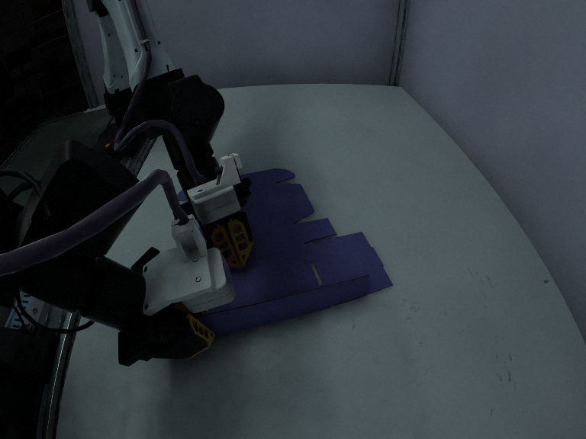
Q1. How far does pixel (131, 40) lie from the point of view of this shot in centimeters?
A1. 30.3 centimetres.

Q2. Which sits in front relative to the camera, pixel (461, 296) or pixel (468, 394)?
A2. Pixel (468, 394).

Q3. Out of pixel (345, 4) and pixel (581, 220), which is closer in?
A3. Pixel (581, 220).

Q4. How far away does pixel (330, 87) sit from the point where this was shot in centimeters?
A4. 84.3 centimetres.

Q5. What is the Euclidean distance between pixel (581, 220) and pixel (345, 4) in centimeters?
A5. 82.7 centimetres.

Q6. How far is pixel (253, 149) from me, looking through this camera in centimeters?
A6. 58.3 centimetres.

